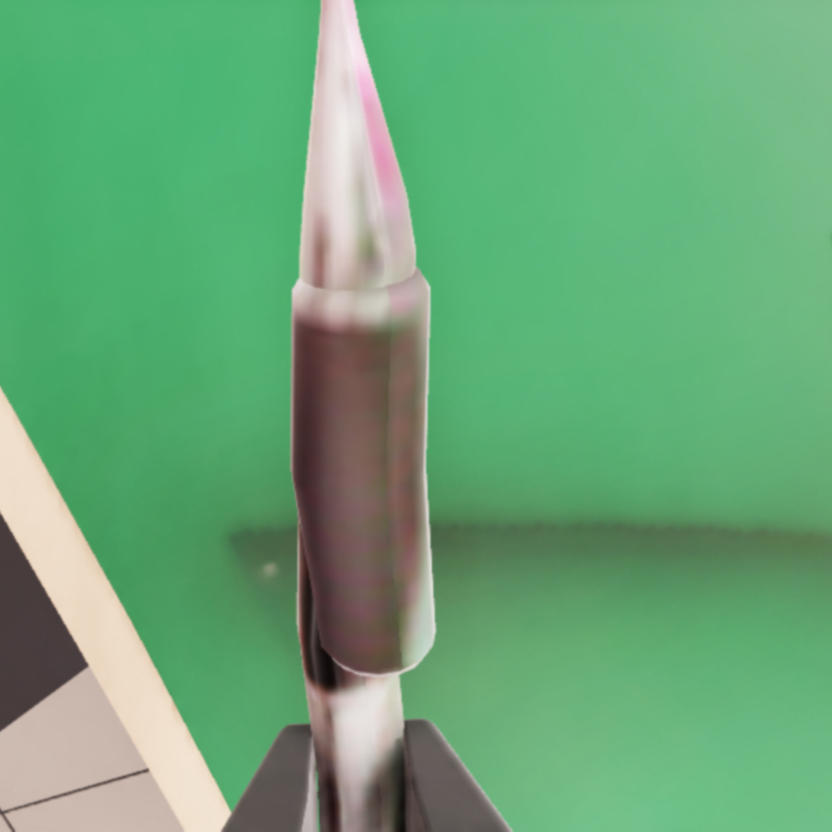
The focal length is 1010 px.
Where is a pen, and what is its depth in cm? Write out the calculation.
Location: (361, 488)
Edge pixels: (290, 416), (427, 415)
Apparent span = √((427 - 290)² + (416 - 415)²) = 137 px
Physical span ≈ 1.1 cm
Depth = focal length × physical span / apparent span = 1010 × 1.1 / 137 = 8.1 cm
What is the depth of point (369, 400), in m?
0.080
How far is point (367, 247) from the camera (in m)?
0.075
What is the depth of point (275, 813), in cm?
8.3
